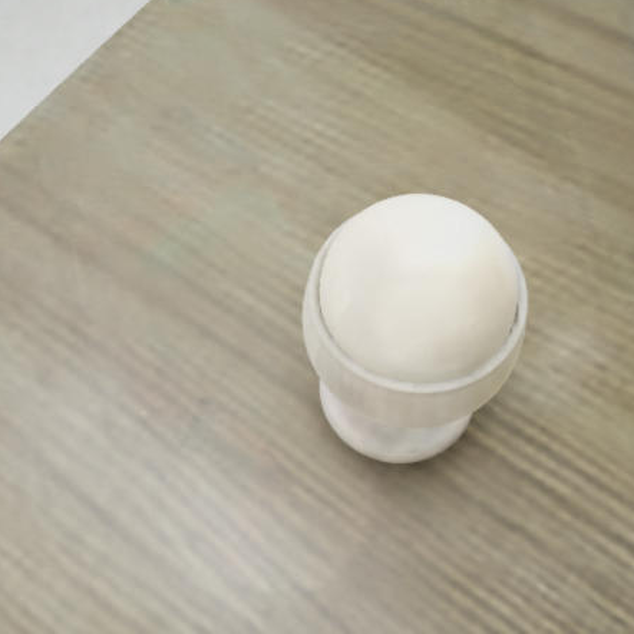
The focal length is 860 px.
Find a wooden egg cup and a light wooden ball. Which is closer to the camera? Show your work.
Wooden egg cup: pixel (367, 425), depth ≈ 22.1 cm
Light wooden ball: pixel (429, 314), depth ≈ 16.2 cm
Comparison: 16.2 < 22.1
Answer: light wooden ball
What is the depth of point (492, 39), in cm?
28.8
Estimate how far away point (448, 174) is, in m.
0.264
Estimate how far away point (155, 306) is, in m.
0.248
